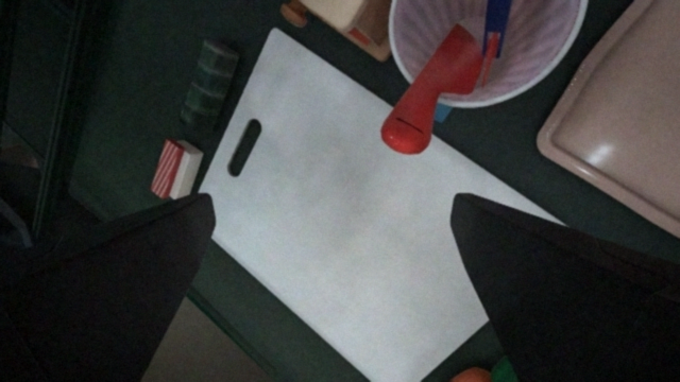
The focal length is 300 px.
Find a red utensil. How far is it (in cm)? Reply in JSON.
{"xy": [415, 109], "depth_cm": 15.4}
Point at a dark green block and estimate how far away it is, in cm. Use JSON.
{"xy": [211, 66], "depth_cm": 33.3}
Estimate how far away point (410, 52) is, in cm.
21.3
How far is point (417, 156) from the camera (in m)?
0.300
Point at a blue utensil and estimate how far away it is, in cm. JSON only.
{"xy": [500, 11], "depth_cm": 18.2}
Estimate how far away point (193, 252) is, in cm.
7.6
